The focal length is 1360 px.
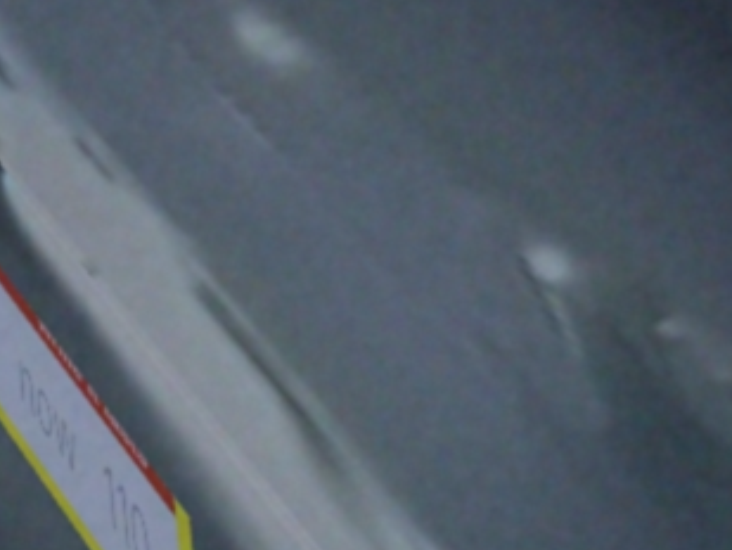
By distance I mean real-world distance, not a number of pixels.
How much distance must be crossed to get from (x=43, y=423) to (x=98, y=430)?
0.071ft

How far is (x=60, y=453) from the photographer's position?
0.30 m

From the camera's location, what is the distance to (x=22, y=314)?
1.006ft

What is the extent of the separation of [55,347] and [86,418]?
0.02 metres

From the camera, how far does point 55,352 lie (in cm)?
29.9

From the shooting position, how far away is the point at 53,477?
0.31 metres

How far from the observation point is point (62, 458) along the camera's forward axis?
30.4 centimetres

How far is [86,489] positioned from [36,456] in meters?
0.02

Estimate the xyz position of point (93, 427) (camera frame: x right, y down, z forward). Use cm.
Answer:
(-5.9, 3.3, 29.3)

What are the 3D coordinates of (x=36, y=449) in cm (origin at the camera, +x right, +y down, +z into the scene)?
(-7.5, 4.0, 31.1)

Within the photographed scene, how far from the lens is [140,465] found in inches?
11.12

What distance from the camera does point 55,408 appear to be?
0.30m

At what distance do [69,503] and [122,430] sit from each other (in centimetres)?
3.0

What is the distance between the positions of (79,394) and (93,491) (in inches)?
0.85

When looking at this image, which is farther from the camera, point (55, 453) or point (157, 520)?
point (55, 453)

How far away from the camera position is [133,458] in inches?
11.17

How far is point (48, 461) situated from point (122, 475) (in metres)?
0.03

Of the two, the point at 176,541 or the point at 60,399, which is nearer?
the point at 176,541

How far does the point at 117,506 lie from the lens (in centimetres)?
29.1

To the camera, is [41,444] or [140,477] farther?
[41,444]

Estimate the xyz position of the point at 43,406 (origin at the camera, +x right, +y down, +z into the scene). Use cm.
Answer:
(-7.2, 2.9, 30.6)
